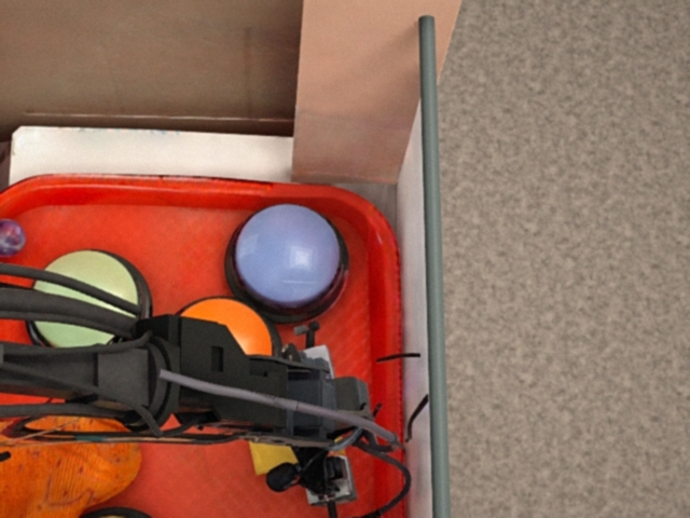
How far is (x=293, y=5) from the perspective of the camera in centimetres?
84.9

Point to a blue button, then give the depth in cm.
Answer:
[278,253], 93.5 cm

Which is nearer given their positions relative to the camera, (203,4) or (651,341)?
(203,4)

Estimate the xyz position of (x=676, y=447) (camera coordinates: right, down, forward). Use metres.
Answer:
(0.413, 0.235, 1.713)

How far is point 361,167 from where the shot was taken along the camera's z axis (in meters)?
0.972

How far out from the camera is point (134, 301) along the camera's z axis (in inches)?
36.45

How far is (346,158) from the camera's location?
0.953 metres

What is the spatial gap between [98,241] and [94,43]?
148 mm

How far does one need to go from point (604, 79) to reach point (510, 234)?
26.0 cm

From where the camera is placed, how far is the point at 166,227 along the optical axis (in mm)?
979

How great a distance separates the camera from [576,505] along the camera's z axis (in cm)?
168.5

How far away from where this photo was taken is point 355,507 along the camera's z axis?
0.929 m

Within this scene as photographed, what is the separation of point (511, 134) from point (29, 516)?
3.525ft

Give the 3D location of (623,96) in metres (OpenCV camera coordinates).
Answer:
(0.375, -0.218, 1.848)

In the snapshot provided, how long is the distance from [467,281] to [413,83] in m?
0.944

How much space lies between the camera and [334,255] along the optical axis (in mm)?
944

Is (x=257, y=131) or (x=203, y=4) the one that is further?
(x=257, y=131)

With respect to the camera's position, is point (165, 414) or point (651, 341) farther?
point (651, 341)
